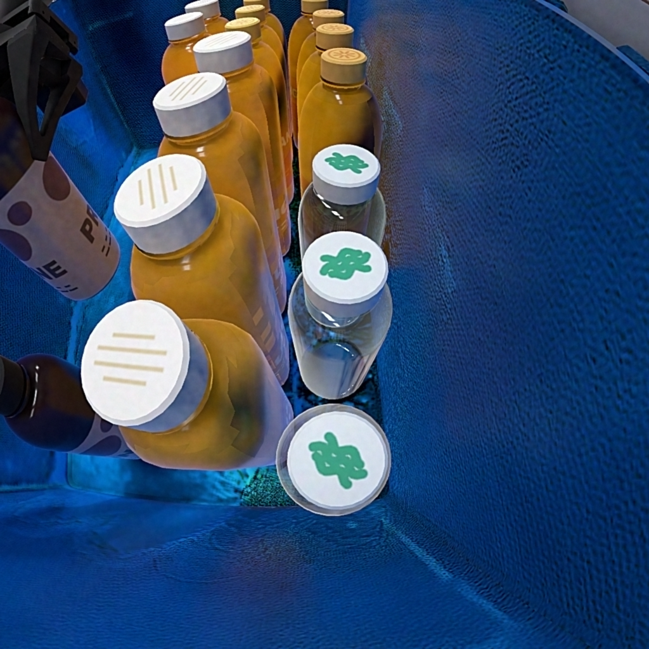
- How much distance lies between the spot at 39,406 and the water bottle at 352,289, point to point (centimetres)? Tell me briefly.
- Looks like 18.7 centimetres.
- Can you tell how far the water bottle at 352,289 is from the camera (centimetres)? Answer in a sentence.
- It's about 14.7 centimetres away.
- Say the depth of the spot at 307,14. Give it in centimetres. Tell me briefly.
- Looks like 25.7 centimetres.
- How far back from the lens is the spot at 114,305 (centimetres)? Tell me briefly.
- Depth: 34.9 centimetres.
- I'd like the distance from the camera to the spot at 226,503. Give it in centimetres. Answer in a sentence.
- It's about 27.1 centimetres away.
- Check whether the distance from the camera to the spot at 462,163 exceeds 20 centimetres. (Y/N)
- N
